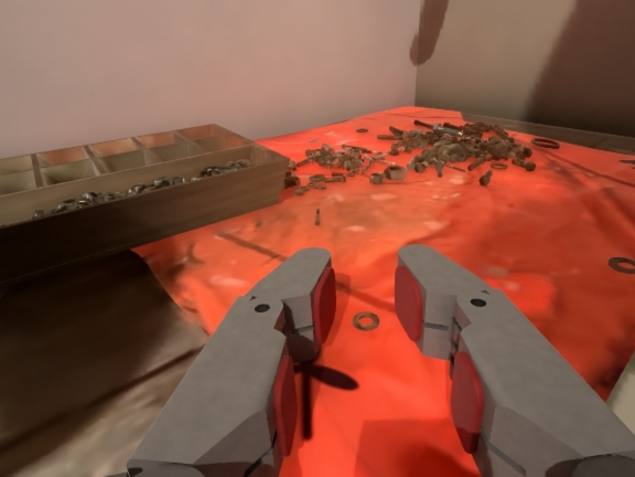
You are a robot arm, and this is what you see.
viewer distance to point column 581, row 180 (m): 0.38
viewer distance to the wooden compartment tray located at column 62, row 240 (m): 0.27
viewer distance to point column 7, row 140 (m): 0.44
viewer distance to point column 304, row 272 (m): 0.18
viewer distance to point column 516, row 279 (m): 0.24
